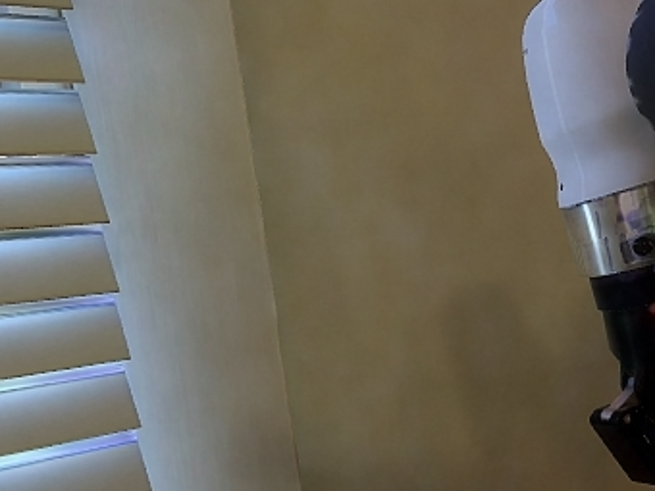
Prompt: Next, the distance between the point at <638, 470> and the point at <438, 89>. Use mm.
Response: Around 434mm

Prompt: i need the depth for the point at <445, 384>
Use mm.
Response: Around 769mm

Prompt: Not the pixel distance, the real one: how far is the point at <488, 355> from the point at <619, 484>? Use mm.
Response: Around 235mm

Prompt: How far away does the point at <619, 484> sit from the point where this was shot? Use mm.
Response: Around 875mm

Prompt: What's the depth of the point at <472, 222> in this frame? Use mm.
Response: Around 815mm

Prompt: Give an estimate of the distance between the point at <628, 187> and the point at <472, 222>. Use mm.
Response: Around 327mm

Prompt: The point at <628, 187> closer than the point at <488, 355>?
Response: Yes

